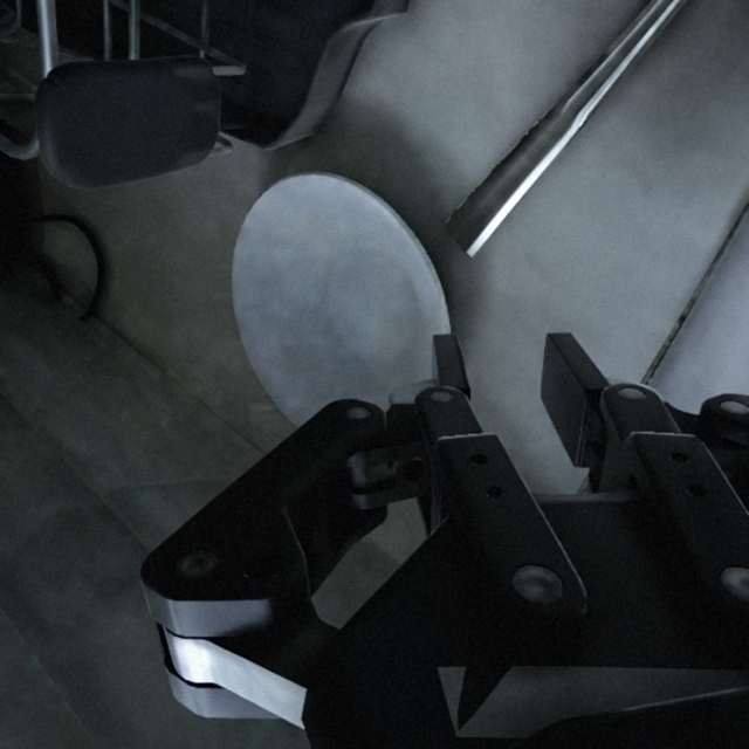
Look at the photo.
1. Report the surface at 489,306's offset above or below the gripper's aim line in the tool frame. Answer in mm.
12 mm down.
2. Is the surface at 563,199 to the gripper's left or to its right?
Right.
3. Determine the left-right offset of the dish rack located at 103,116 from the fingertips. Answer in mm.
123 mm left.
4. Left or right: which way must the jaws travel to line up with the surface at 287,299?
Left.
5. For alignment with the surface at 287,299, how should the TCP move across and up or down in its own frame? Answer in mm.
89 mm left / 28 mm down.
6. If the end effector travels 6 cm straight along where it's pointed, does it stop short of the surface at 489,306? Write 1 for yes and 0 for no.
1
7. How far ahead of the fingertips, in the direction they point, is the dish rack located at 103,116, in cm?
3.8 cm.
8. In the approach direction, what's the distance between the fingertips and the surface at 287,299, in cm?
14.5 cm.
